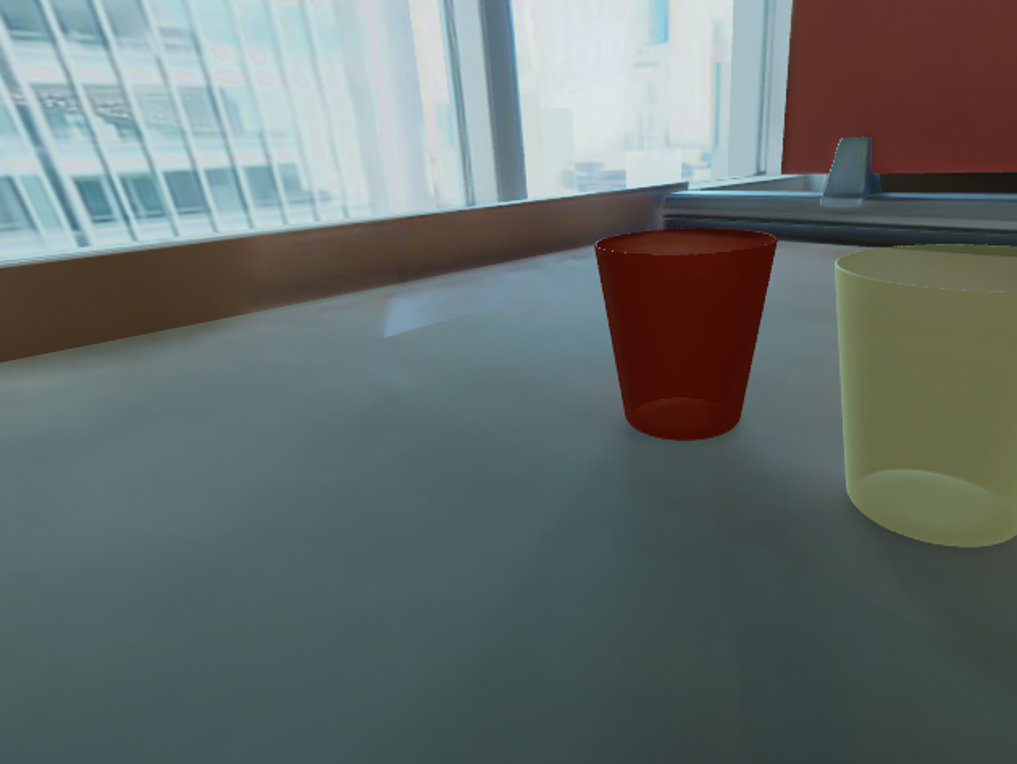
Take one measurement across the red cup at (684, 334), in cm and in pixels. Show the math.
Actual span ≈ 6.2 cm
Opposite edges: (610, 334), (758, 334)
Apparent span = 758 − 610 = 148 px
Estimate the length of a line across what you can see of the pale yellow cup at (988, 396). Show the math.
Actual span ≈ 10.1 cm
Opposite edges: (988, 245), (988, 545)
Apparent span = 545 − 245 = 300 px
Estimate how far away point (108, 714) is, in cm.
14.7
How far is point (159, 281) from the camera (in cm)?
50.9
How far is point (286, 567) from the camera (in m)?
0.20
